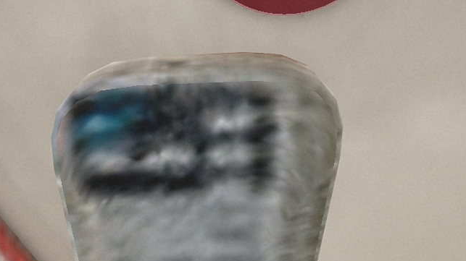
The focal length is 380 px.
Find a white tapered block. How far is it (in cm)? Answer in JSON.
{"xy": [183, 197], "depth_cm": 8.6}
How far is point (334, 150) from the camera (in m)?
0.080
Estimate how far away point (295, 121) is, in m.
0.077
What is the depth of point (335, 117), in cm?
7.7
